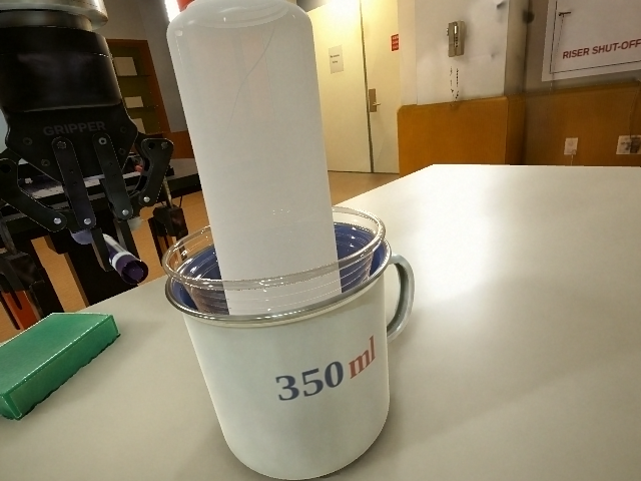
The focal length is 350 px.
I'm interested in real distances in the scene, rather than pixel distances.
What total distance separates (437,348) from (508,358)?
0.129 ft

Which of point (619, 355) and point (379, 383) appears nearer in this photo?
point (379, 383)

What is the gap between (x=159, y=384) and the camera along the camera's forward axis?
0.222 m

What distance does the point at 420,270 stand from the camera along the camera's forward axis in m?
0.321

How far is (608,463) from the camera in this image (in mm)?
144

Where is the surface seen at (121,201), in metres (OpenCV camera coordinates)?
(-0.161, -0.031, 0.287)

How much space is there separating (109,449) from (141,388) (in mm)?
43

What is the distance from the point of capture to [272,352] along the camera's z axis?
0.123m

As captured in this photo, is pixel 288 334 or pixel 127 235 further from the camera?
pixel 127 235

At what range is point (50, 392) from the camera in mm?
226

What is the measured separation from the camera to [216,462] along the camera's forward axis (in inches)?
6.55

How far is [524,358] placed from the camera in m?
0.204

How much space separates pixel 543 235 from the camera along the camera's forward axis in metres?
0.356

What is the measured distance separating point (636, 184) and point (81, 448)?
0.640 meters

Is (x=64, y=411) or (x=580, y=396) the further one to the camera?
(x=64, y=411)

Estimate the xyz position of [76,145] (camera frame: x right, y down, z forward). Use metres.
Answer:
(-0.181, -0.070, 0.262)

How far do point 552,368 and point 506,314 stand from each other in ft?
0.177

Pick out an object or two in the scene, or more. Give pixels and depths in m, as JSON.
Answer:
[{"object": "green sponge", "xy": [54, 335], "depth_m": 0.256}, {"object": "white mug", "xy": [271, 417], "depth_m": 0.135}]
